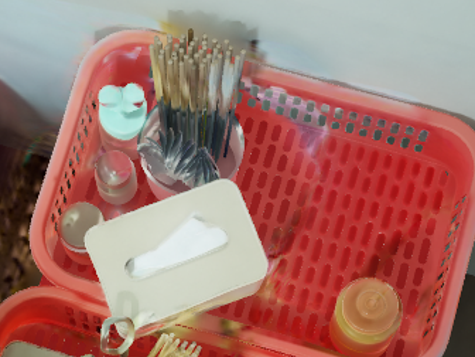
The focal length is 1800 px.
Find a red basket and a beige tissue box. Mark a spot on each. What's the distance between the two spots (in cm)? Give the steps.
Red basket: at (461, 156), depth ≈ 200.5 cm
Beige tissue box: at (133, 235), depth ≈ 187.2 cm
Offset in the image plane ≈ 37.3 cm
Depth offset = 200.5 − 187.2 = 13.3 cm
Distance = √(offset in the image plane² + depth offset²) = √(37.3² + 13.3²) = 39.6 cm
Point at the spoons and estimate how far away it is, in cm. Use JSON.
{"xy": [188, 170], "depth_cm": 189.8}
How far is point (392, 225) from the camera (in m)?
2.049
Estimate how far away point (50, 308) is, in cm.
197.7
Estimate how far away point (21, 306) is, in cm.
195.4
